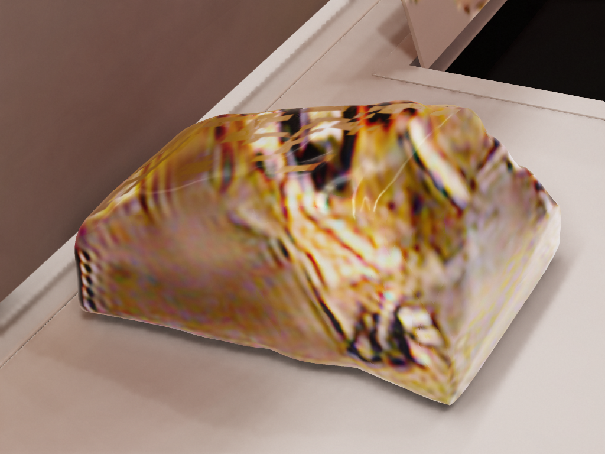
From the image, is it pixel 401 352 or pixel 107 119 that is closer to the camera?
pixel 401 352

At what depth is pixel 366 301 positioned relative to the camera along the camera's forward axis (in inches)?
15.74

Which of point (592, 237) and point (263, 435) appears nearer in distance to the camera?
point (263, 435)

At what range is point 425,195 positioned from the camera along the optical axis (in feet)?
1.314

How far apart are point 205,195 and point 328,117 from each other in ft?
0.170

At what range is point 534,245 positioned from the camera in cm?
44.0

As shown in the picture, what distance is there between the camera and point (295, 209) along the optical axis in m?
0.397

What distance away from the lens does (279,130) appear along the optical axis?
1.447 ft

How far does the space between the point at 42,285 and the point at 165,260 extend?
74 millimetres

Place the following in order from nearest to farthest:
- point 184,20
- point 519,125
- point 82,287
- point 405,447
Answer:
point 405,447 → point 82,287 → point 184,20 → point 519,125

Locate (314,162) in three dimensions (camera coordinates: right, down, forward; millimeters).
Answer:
(4, -20, 410)

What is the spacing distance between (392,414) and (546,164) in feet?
0.504

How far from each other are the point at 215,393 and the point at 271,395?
19 millimetres

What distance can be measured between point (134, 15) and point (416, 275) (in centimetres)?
14.9

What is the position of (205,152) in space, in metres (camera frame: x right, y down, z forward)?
(-0.034, -0.026, 0.445)

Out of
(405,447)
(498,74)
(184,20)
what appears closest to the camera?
(405,447)

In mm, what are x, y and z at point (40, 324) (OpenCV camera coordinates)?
(-94, 35, 459)

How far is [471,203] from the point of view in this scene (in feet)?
1.356

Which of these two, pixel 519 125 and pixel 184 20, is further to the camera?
pixel 519 125

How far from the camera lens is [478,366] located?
0.418m

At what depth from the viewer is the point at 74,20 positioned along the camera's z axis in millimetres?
432

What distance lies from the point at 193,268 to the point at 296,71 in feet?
0.638

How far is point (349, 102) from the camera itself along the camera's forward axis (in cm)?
56.8
